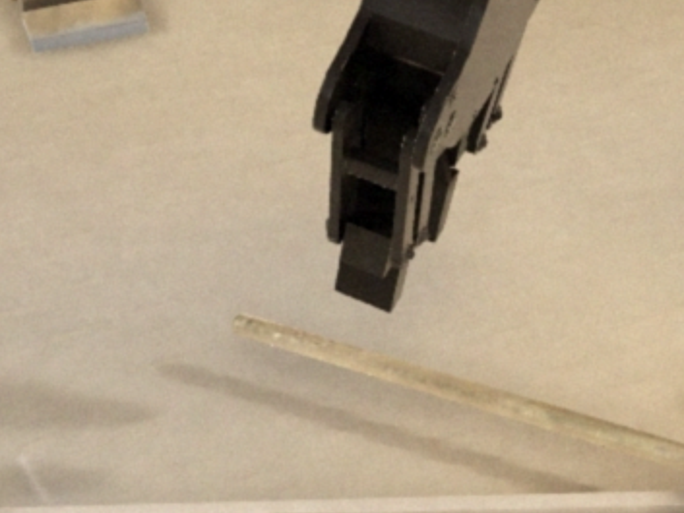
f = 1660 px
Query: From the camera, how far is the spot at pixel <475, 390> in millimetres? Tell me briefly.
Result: 432mm or so.
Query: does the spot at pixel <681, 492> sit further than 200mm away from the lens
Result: Yep.
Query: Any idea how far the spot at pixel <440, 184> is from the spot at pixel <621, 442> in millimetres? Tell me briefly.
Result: It's about 78mm.
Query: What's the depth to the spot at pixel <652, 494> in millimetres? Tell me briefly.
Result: Somewhere near 409mm.
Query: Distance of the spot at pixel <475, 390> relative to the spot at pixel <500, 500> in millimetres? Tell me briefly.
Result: Roughly 34mm in a straight line.
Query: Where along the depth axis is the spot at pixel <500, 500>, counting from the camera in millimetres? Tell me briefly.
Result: Maybe 410mm.
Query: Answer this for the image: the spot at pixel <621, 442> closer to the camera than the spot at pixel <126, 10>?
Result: Yep.
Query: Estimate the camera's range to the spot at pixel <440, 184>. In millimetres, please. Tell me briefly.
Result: It's roughly 408mm from the lens.
